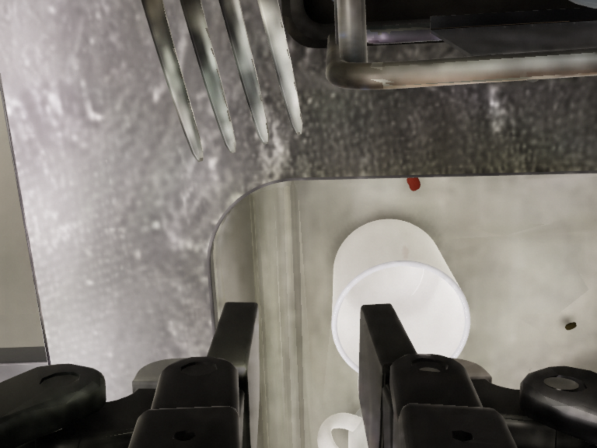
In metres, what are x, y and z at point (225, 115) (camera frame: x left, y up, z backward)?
(0.013, 0.020, -0.125)

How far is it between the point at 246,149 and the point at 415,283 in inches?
8.35

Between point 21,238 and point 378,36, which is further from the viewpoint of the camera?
point 21,238

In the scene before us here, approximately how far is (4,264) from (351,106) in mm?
1138

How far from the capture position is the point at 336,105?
29.1 centimetres

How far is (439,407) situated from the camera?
0.259 feet

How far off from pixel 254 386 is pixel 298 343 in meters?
0.37

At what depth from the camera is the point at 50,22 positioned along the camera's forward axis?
11.16 inches

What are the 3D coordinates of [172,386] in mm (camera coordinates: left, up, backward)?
(18, -23, -96)

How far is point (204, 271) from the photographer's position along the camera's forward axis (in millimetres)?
319

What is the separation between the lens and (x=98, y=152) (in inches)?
11.87

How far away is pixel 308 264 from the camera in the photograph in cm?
47.1

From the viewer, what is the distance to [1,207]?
1227 millimetres

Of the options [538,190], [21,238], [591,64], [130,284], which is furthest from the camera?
[21,238]

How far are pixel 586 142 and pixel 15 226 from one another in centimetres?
114.6

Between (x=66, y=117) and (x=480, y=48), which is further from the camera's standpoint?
(x=66, y=117)

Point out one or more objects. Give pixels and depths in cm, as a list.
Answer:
- fork [168, 53]: 12.4 cm

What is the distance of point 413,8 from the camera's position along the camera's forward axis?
260mm
